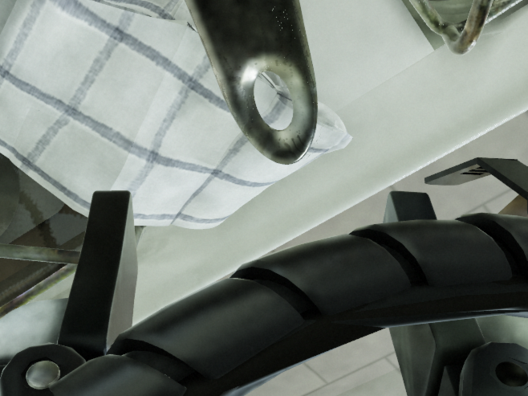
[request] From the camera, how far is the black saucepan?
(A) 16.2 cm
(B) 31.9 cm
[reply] (A)
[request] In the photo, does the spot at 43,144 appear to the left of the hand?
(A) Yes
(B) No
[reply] (A)
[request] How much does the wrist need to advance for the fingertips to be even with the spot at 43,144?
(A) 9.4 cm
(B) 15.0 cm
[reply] (B)
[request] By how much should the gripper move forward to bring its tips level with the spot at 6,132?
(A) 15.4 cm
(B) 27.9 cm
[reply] (A)
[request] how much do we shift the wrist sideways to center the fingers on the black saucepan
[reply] right 0.4 cm
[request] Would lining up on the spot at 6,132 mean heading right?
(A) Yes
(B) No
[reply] (B)
